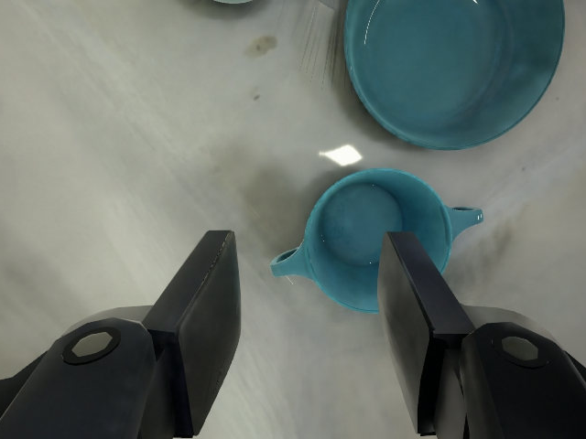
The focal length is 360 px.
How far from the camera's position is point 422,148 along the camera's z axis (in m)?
0.286

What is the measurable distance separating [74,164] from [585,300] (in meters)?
0.259

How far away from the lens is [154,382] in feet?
0.153

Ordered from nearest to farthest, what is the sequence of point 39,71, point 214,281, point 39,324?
1. point 214,281
2. point 39,324
3. point 39,71

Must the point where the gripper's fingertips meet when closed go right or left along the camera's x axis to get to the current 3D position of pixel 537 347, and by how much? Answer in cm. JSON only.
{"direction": "right", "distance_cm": 2.4}

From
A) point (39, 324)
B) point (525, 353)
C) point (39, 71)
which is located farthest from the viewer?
point (39, 71)

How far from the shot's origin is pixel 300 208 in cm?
29.4

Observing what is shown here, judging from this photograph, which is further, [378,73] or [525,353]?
[378,73]

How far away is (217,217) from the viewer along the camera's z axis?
277 mm

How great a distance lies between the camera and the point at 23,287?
0.358 ft

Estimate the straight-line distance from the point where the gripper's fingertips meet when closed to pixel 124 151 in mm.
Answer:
179

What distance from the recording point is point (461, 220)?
229 mm

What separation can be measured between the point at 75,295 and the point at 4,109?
9.1 cm

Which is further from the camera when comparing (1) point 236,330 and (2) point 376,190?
(2) point 376,190

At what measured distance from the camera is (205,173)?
0.930 feet

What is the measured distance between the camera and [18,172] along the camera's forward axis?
0.138 m

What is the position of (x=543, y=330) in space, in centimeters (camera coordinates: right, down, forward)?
(3.7, 1.6, 5.1)

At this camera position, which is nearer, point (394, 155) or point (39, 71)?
point (39, 71)

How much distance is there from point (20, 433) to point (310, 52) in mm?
285

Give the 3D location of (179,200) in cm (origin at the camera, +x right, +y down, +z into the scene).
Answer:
(-7.5, -1.3, 24.4)

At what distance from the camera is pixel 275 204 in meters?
0.293

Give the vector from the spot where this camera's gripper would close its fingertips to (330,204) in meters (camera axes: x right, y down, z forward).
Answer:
(0.026, -0.024, 0.202)

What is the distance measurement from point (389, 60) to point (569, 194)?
16.3cm

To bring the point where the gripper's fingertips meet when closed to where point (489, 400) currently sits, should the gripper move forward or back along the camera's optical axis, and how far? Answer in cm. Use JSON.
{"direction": "back", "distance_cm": 5.3}

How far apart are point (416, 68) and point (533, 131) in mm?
111

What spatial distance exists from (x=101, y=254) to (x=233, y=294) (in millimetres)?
94

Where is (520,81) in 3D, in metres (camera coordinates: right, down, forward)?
(0.165, -0.100, 0.253)
